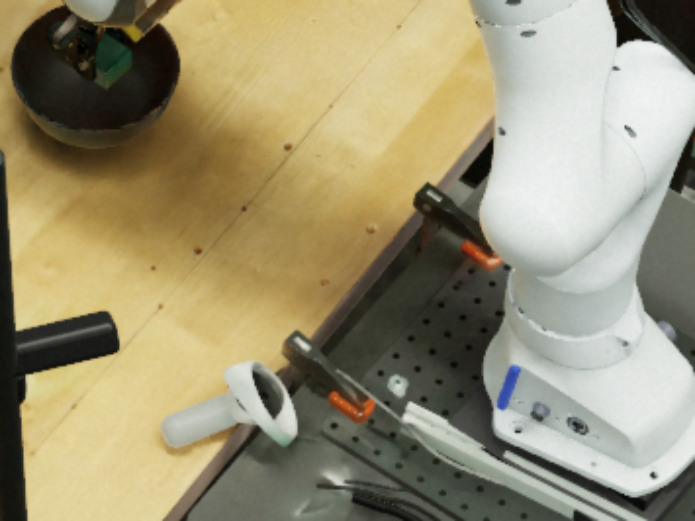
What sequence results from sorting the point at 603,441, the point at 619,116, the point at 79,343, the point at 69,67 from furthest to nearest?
the point at 69,67
the point at 603,441
the point at 619,116
the point at 79,343

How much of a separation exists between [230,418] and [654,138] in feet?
1.76

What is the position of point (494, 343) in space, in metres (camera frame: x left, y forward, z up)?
(-0.138, 3.597, -0.078)

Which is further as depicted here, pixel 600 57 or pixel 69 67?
pixel 69 67

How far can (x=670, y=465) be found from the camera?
3551 millimetres

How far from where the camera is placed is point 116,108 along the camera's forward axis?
3844 mm

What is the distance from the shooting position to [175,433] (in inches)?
141.30

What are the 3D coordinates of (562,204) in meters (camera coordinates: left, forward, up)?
(-0.183, 3.257, 0.047)

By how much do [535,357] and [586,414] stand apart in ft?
0.23

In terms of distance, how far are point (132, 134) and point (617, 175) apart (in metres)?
0.66

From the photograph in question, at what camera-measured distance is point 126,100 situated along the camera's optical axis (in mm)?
3849

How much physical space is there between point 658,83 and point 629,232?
0.15 meters

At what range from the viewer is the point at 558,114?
3.24m

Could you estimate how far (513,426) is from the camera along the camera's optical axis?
3.57 m

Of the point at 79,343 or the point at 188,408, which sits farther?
the point at 188,408

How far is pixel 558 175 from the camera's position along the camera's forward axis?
128.14 inches

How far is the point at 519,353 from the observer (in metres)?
3.52
